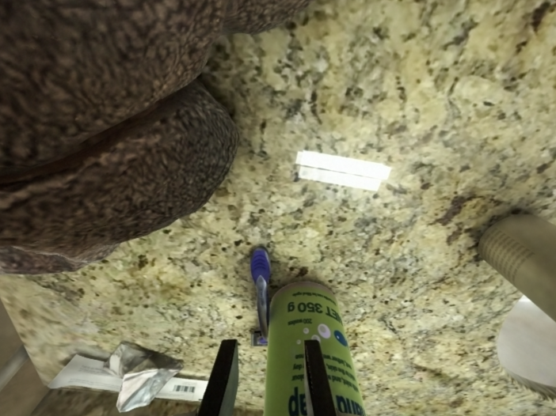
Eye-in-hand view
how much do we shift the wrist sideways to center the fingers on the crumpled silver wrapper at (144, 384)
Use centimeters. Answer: Left 15 cm.
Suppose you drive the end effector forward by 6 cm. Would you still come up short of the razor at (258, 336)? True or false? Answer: True.
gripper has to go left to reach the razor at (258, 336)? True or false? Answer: True.
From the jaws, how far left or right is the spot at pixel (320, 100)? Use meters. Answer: Right 0.03 m.
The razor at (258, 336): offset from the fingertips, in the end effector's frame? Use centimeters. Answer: Left 2 cm / down 10 cm / forward 12 cm.
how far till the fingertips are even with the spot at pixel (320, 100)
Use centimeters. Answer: 5 cm.
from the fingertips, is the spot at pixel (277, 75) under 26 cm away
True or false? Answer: True.
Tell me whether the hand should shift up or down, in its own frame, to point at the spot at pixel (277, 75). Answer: Up.
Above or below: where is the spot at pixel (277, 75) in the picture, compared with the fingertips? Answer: Above.
